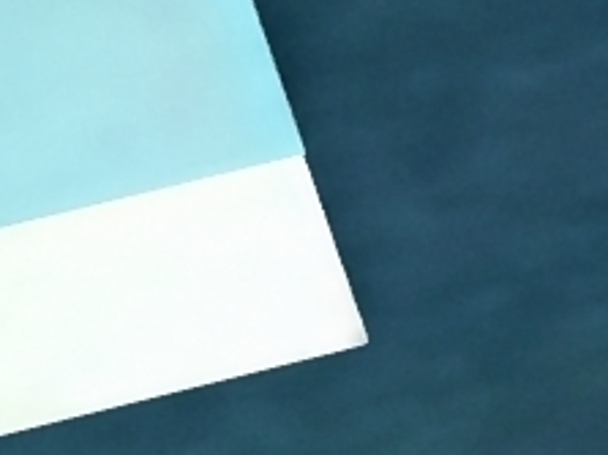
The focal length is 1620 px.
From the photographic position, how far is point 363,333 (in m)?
0.262

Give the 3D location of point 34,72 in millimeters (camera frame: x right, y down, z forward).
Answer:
(-37, -21, 225)

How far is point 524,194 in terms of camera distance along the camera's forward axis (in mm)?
252

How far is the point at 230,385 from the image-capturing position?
27.1 centimetres

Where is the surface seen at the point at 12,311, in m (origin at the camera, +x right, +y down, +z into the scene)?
(-0.045, 0.013, 0.252)

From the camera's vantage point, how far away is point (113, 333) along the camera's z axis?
0.256 meters

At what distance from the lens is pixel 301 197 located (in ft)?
0.798

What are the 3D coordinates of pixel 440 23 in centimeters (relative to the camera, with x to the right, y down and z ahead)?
(2.0, -2.9, 23.1)

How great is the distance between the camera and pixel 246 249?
249 mm

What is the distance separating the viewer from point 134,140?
0.767ft

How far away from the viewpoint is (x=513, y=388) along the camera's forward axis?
10.93 inches

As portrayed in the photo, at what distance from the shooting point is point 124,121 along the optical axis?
0.232 m
